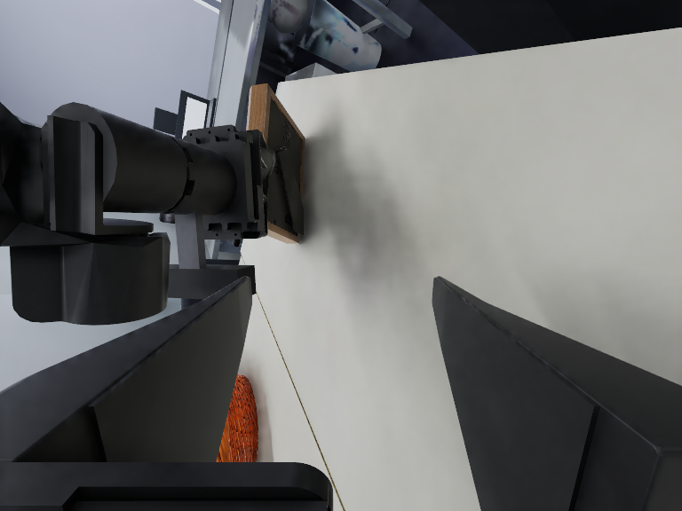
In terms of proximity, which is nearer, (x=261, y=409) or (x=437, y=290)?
(x=437, y=290)

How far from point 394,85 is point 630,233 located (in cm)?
23.0

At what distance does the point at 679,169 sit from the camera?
4.59 inches

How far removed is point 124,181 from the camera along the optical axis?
152 millimetres

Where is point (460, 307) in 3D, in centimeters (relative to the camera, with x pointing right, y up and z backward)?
(3.8, -1.7, -8.9)

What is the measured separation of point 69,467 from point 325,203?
347 mm

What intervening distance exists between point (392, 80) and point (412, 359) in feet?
0.867

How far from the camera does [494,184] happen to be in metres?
0.182

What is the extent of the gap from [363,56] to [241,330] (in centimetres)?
184.5

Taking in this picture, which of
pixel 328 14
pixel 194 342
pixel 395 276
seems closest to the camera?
pixel 194 342

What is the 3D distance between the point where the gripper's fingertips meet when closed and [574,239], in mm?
126

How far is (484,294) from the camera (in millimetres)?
180

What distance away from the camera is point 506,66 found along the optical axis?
0.183 meters

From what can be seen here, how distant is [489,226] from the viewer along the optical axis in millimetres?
181

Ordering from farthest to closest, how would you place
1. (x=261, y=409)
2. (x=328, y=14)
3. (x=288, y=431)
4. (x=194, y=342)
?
(x=328, y=14) > (x=261, y=409) > (x=288, y=431) > (x=194, y=342)

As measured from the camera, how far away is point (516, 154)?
0.172m

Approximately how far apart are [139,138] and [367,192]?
19.6 cm

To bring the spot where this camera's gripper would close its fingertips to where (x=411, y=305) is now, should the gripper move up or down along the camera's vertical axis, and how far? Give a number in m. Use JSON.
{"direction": "down", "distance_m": 0.027}

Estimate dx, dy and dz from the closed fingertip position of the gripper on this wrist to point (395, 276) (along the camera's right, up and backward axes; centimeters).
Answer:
(4.8, -0.4, -13.3)

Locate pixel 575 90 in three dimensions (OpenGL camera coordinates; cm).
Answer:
(12.6, 8.9, -15.0)

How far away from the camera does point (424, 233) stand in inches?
8.86

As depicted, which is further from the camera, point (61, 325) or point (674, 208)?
point (61, 325)

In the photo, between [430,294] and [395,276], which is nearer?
[430,294]

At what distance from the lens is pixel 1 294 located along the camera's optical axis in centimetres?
87.8

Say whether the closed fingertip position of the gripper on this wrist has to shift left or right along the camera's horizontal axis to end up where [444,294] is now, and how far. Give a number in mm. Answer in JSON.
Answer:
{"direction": "right", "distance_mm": 37}

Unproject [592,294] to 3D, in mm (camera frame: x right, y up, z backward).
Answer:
(122, -19, -136)

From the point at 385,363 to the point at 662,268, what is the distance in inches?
7.25
